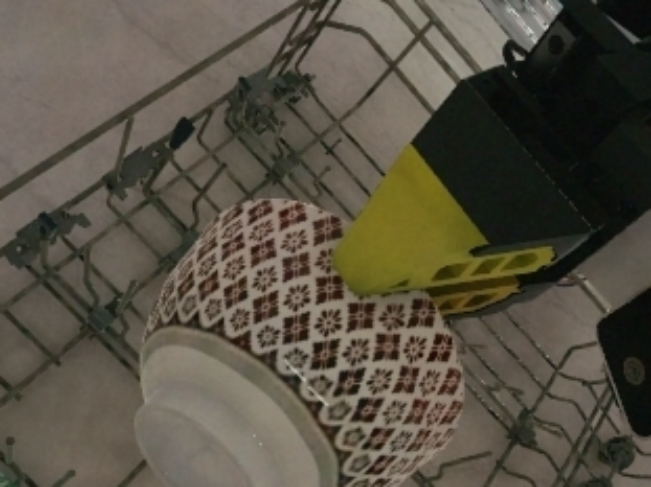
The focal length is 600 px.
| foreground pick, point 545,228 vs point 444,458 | Point 545,228 |
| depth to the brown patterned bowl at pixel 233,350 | 0.164 m |
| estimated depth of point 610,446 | 0.563 m |
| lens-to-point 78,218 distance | 0.376 m |
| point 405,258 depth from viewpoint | 0.162 m |
